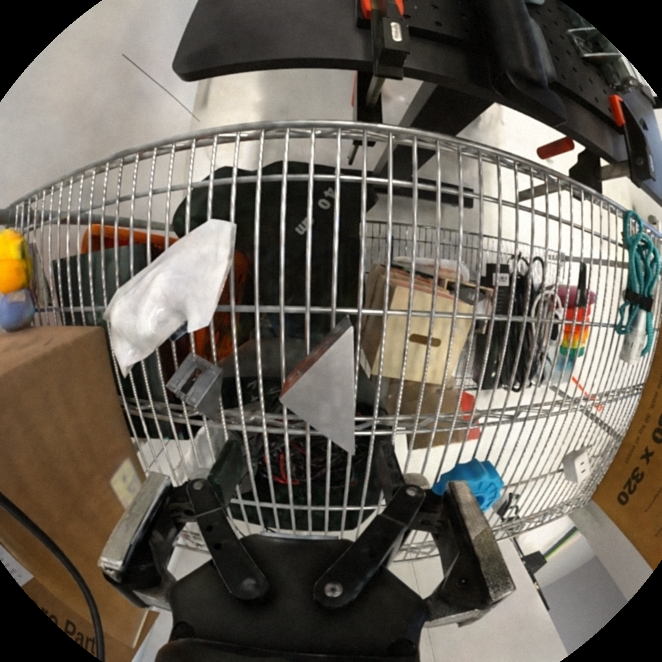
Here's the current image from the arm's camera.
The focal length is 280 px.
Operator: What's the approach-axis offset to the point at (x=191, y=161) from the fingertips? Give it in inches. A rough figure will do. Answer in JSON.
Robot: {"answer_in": 3}
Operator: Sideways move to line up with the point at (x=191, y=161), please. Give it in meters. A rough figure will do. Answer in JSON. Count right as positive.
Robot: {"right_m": -0.10}
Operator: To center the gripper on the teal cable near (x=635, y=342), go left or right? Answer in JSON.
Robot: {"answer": "right"}
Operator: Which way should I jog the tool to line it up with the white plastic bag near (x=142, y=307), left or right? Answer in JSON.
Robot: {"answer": "left"}
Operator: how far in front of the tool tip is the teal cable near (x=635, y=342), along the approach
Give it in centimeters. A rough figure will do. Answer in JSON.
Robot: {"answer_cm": 4}
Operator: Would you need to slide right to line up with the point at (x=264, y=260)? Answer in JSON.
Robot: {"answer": false}
